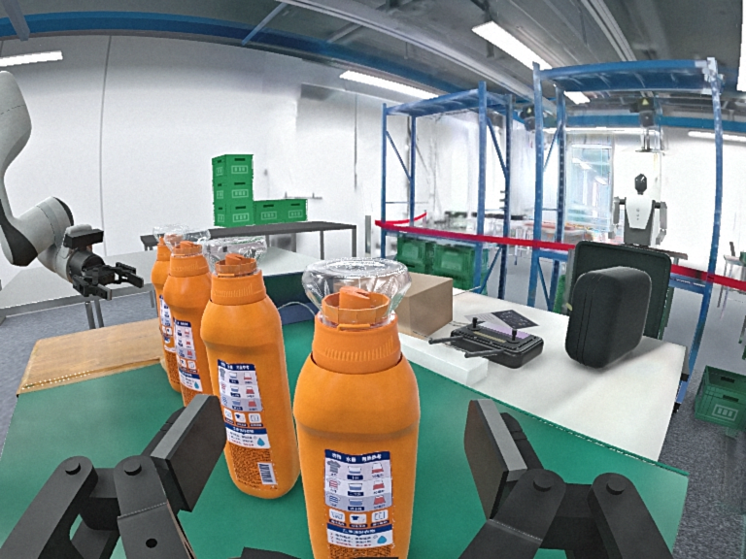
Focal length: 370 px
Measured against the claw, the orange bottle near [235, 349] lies left.
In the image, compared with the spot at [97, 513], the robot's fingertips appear higher.
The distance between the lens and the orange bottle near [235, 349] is 324 millimetres.
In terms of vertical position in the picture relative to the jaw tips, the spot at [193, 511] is further down.
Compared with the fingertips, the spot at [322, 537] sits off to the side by 29 millimetres to the left.
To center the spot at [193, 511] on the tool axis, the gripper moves 200 millimetres to the left and 272 millimetres down.
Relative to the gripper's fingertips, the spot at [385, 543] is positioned 20 millimetres to the right, 185 millimetres down and 70 millimetres forward.
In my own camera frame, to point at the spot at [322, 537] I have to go down.
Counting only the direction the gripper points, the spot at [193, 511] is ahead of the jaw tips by 147 millimetres.
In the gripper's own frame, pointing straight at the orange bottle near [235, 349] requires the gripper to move down.
